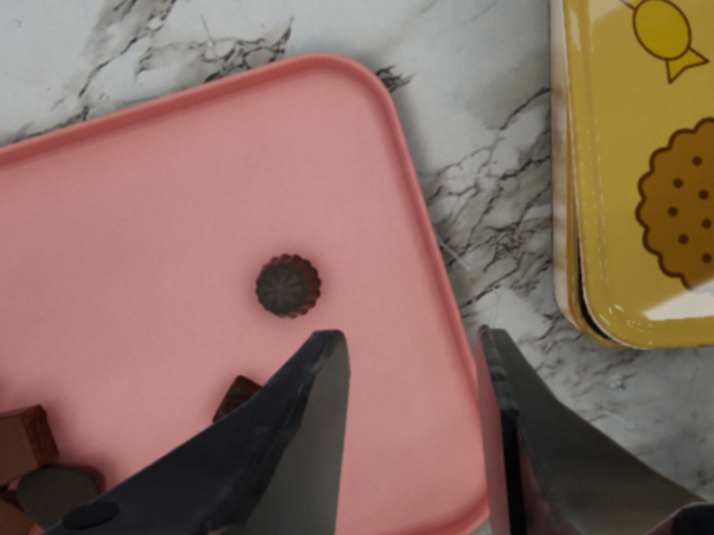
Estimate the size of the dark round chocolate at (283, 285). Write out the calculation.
Real span ≈ 2.8 cm
Endpoints: (255, 282), (318, 289)
Apparent span = √((318 − 255)² + (289 − 282)²) = 63 px
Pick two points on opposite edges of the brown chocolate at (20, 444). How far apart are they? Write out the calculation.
Real span ≈ 2.8 cm
Endpoints: (8, 411), (31, 471)
Apparent span = √((31 − 8)² + (471 − 411)²) = 64 px
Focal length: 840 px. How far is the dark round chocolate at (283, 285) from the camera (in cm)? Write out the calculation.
Distance from the camera = focal length × real span ÷ apparent span = 840 × 2.8 ÷ 63 = 37.3 cm
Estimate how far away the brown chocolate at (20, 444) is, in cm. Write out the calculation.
Distance from the camera = focal length × real span ÷ apparent span = 840 × 2.8 ÷ 64 = 36.8 cm
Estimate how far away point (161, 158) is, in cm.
37.3
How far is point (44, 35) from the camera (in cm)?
37.5
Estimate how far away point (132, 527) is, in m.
0.073
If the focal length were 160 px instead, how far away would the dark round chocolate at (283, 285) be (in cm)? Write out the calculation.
Distance from the camera = focal length × real span ÷ apparent span = 160 × 2.8 ÷ 63 = 7.1 cm
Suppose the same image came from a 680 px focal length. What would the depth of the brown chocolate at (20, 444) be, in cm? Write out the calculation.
Distance from the camera = focal length × real span ÷ apparent span = 680 × 2.8 ÷ 64 = 29.7 cm
